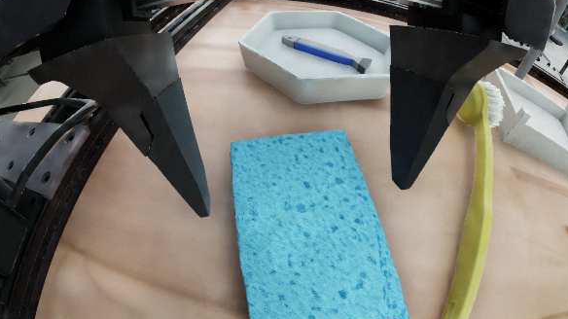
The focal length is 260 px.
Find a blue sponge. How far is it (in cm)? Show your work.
Pixel: (312, 245)
Opposite edges: (239, 251), (381, 226)
Size in pixels = sqrt((381 - 239)^2 + (251 - 226)^2) = 144 px
Actual size ≈ 6.2 cm
Distance = focal length * actual size / size in pixels = 260 * 6.2 / 144 = 11.2 cm
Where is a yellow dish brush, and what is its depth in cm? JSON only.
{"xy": [478, 101], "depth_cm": 14.8}
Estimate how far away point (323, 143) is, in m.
0.134
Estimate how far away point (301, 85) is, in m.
0.152
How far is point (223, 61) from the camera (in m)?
0.196
